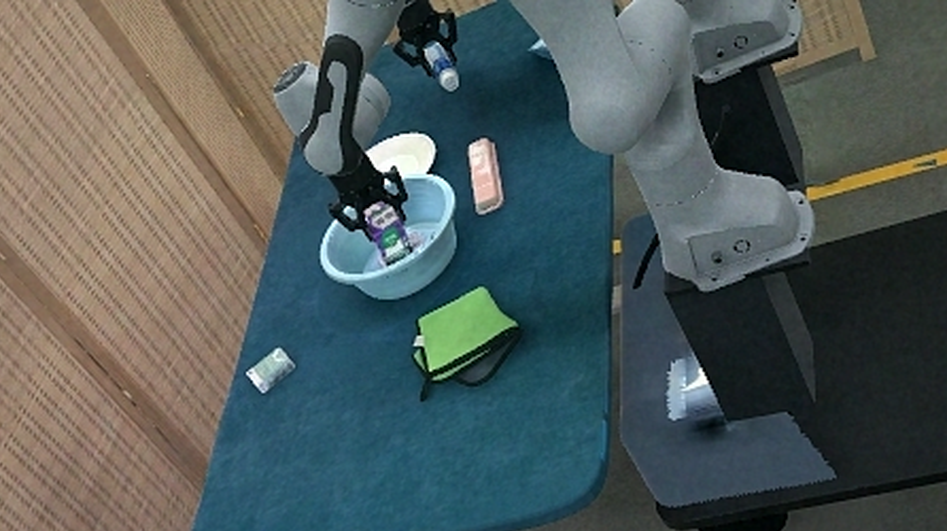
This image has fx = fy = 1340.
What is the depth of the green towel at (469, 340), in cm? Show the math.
Real size ≈ 17.0 cm
Edge pixels: (418, 367), (511, 319)
Apparent size = √((511 − 418)² + (367 − 319)²) = 105 px
Depth = focal length × real size ÷ apparent size = 1340 × 17.0 ÷ 105 = 217.0 cm
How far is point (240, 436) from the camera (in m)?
2.263
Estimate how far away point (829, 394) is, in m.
2.423
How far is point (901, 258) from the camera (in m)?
2.550
